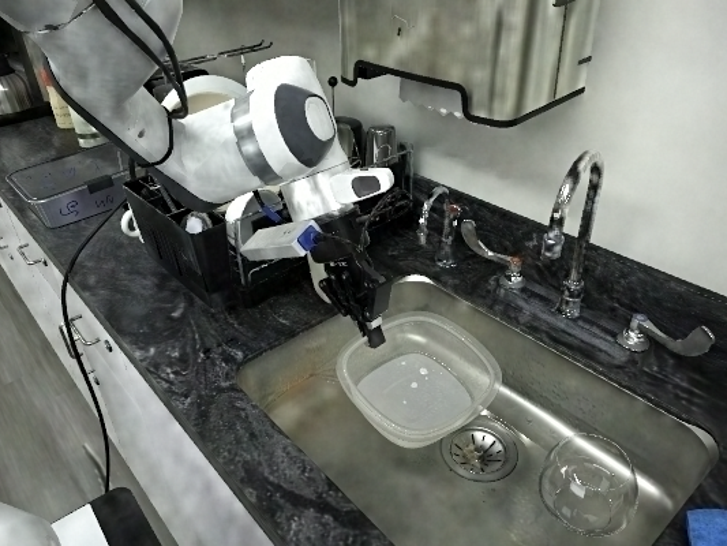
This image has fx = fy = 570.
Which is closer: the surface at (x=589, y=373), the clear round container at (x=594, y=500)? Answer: The clear round container at (x=594, y=500)
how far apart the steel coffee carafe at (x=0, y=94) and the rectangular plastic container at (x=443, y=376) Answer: Roughly 66.7 inches
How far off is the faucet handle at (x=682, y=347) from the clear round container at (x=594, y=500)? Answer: Roughly 8.8 inches
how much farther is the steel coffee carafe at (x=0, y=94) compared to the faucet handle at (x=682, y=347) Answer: Roughly 38.3 inches
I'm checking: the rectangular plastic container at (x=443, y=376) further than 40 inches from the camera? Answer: No
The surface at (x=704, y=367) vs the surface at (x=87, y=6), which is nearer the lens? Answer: The surface at (x=87, y=6)
